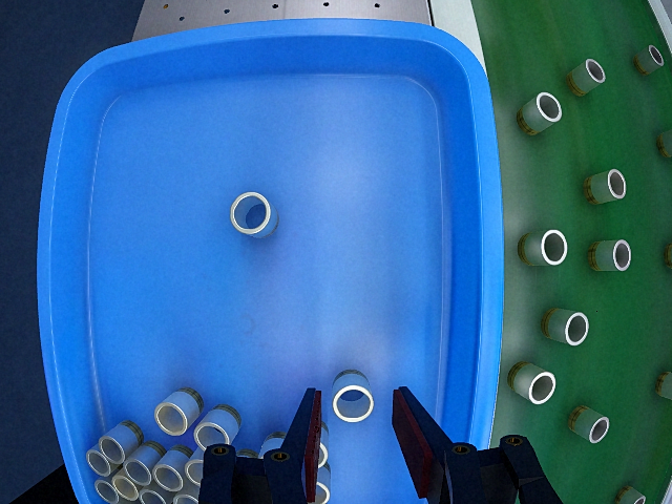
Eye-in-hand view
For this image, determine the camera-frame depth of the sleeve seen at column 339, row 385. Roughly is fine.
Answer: 7 in.
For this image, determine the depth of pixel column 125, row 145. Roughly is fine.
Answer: 8 in.
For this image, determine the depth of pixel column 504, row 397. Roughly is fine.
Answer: 9 in.
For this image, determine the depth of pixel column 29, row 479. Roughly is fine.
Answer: 35 in.
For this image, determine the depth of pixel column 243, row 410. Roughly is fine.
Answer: 8 in.
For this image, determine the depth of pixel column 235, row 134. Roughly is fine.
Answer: 8 in.
